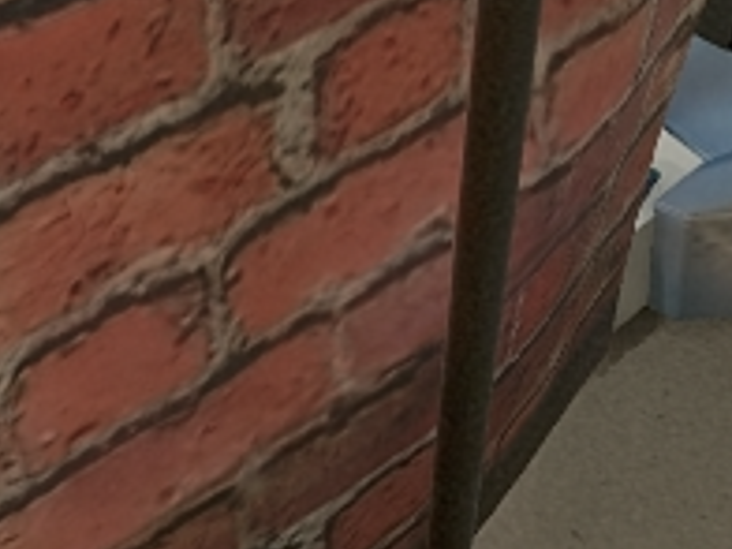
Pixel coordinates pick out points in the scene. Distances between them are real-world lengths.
distance pixel (166, 367) to pixel (270, 121)	4 inches.
pixel (106, 472) ↔ pixel (304, 479) distance	5 inches.
lens-to-pixel (65, 28) distance	17 inches.
camera depth of pixel (98, 5)	18 inches.
pixel (367, 65) camera depth	23 inches.
